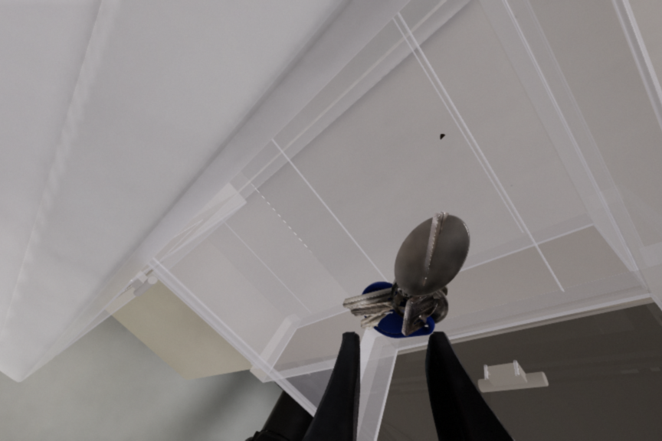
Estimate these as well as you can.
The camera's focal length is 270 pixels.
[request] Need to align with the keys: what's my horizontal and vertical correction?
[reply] 1.4 cm to the right, 0.2 cm up
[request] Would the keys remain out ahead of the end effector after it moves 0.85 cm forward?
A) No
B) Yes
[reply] B) Yes
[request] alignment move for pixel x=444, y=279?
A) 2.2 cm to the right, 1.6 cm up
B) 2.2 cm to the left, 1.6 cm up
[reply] A) 2.2 cm to the right, 1.6 cm up
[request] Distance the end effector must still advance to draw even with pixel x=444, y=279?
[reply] 2.0 cm
